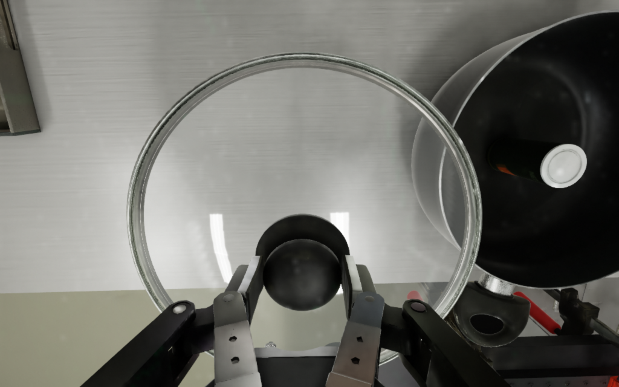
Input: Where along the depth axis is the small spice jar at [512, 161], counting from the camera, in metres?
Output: The depth is 0.298 meters.
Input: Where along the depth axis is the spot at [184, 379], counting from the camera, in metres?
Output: The depth is 1.591 meters.
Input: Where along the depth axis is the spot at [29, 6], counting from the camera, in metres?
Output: The depth is 0.301 meters.
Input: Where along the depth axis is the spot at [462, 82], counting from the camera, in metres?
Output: The depth is 0.258 meters.
